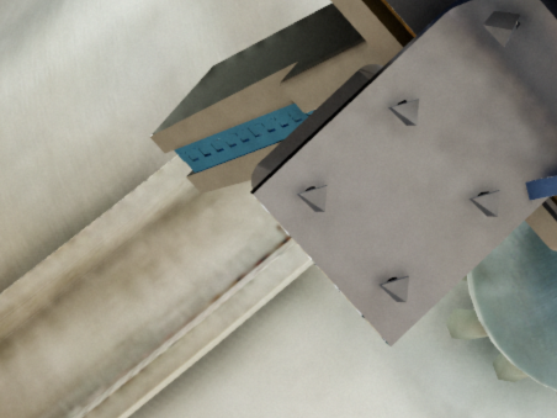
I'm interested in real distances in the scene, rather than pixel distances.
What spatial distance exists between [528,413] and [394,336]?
229 mm

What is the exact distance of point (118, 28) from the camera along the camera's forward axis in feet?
2.243

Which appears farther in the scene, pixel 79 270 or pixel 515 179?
pixel 79 270

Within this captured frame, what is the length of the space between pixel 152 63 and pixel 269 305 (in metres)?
0.050

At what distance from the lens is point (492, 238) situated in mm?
478

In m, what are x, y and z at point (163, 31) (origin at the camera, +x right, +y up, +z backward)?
(-0.021, 0.033, -0.691)

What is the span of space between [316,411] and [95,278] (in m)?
0.048

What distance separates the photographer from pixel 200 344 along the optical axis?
26.73 inches

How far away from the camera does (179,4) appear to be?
2.268 ft

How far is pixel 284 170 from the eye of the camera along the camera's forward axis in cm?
47.1

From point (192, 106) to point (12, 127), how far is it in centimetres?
11.2

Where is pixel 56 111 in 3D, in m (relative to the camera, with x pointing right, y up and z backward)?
(-0.041, 0.018, -0.682)

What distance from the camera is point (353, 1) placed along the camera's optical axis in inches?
19.47

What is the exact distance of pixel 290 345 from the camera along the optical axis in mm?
696

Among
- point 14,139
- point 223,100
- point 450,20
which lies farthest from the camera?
point 14,139

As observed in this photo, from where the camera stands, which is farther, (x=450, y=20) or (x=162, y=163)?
(x=162, y=163)

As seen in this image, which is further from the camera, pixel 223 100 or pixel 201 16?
pixel 201 16

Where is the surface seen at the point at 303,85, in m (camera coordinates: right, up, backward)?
(0.004, 0.017, -0.528)

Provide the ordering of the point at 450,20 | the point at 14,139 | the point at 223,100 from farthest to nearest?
1. the point at 14,139
2. the point at 223,100
3. the point at 450,20

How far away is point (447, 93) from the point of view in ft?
1.556

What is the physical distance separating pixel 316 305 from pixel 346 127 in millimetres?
229

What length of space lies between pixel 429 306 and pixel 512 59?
33mm

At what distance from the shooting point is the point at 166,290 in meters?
0.688
